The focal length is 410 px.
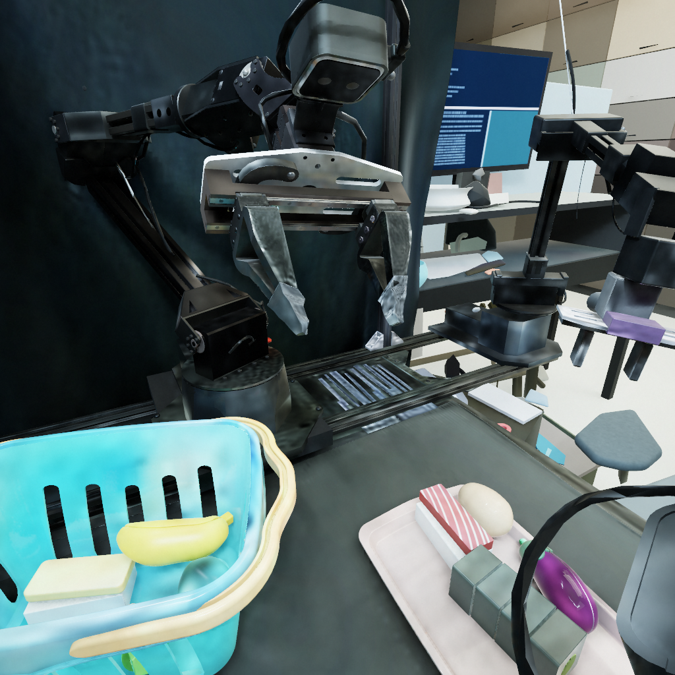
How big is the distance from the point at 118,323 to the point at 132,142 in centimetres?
24.8

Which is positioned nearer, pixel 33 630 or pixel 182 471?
pixel 33 630

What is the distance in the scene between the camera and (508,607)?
1.006 ft

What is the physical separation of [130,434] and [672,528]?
37.8 cm

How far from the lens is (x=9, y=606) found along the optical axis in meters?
0.34

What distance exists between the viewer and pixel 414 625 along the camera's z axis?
0.32 meters

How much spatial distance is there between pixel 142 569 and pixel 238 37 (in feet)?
2.04

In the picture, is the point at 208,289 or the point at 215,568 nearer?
the point at 215,568

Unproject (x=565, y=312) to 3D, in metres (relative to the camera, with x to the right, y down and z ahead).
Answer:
(0.212, -0.023, 0.385)

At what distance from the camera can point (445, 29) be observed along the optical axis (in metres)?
0.71

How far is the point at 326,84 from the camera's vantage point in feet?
0.80

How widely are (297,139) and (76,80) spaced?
1.301 feet

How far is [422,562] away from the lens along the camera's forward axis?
1.257 feet

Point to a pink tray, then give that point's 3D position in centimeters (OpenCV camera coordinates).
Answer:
(465,650), at (9.7, 23.8, 31.4)

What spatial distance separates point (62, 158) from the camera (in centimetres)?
49.9

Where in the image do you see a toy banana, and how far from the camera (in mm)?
(140,549), 338 mm

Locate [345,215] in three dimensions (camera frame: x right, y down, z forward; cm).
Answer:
(0.6, -9.5, 32.0)

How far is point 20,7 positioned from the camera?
0.43m

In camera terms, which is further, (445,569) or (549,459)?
(549,459)
